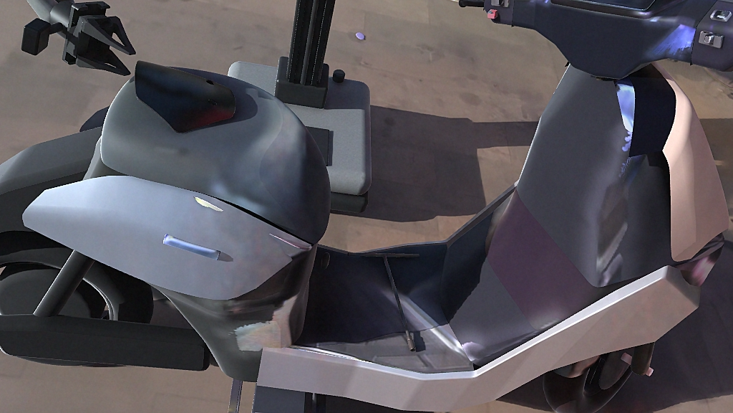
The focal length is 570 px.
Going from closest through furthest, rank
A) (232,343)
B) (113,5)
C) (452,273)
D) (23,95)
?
1. (232,343)
2. (452,273)
3. (23,95)
4. (113,5)

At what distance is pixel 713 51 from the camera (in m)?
0.76

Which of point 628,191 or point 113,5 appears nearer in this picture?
point 628,191

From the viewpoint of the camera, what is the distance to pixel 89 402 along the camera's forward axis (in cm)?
131.9

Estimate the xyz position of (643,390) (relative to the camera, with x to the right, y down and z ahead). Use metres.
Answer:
(0.801, 0.530, 1.657)

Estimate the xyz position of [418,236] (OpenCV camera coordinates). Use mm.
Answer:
(166, 97, 1830)

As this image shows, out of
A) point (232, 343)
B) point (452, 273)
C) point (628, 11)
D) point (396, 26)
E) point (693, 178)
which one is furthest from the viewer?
point (396, 26)

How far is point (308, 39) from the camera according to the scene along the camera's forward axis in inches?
63.47

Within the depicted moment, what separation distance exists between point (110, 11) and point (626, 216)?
2035 millimetres

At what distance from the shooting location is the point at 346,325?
1.24m

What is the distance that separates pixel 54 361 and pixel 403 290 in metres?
0.82

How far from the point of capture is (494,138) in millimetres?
2217

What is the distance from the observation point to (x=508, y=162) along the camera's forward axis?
214.8 centimetres

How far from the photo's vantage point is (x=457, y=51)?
8.312 ft

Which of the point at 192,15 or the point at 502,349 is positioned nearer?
the point at 502,349

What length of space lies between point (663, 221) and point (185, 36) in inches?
72.58

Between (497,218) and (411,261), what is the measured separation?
0.26 meters

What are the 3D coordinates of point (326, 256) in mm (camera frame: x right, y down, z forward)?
(-78, 98, 1128)

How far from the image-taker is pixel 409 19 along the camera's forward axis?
8.581 feet

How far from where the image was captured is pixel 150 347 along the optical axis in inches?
45.27

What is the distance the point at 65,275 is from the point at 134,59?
48.67 inches

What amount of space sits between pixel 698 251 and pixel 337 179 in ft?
3.09

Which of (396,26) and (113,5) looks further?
(396,26)
